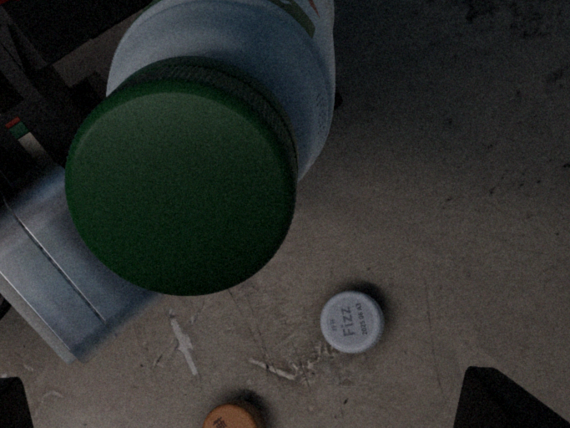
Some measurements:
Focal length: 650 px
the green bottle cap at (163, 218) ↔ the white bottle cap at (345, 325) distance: 22 centimetres.
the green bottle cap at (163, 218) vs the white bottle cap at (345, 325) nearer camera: The green bottle cap.
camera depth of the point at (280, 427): 33 centimetres.
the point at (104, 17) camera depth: 19 centimetres.
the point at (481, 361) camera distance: 31 centimetres.
